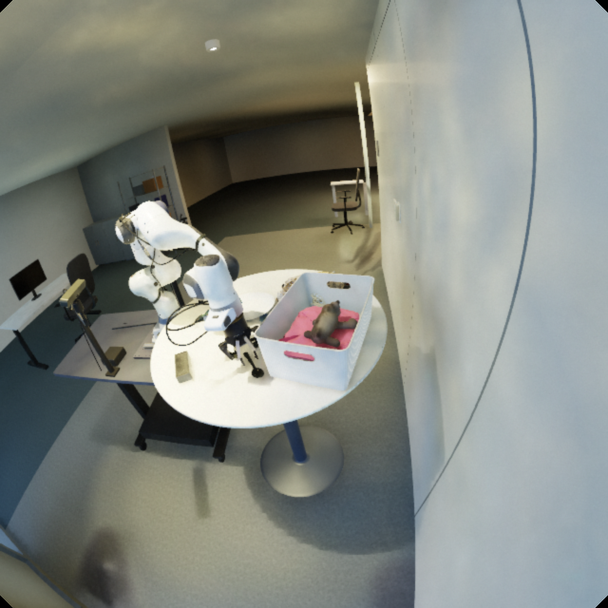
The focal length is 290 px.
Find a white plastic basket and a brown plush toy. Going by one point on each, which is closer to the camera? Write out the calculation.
White plastic basket: at (358, 298), depth ≈ 101.8 cm
Brown plush toy: at (323, 319), depth ≈ 81.2 cm
Depths: 81.2 < 101.8
Answer: brown plush toy
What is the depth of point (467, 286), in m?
0.735
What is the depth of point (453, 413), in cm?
84.0
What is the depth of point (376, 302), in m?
1.107
